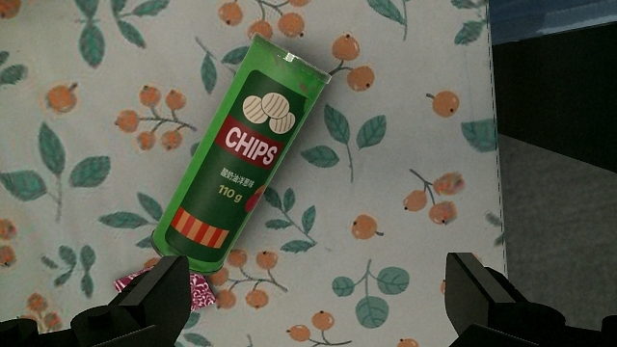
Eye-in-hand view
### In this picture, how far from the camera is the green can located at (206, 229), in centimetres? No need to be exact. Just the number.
35

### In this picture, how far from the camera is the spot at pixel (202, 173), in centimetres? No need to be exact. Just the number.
35

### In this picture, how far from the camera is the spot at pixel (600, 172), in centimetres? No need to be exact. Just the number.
115

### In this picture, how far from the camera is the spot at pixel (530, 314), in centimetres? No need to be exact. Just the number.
10

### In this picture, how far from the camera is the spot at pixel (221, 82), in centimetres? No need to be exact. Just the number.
40

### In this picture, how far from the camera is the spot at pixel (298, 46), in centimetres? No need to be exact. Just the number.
39

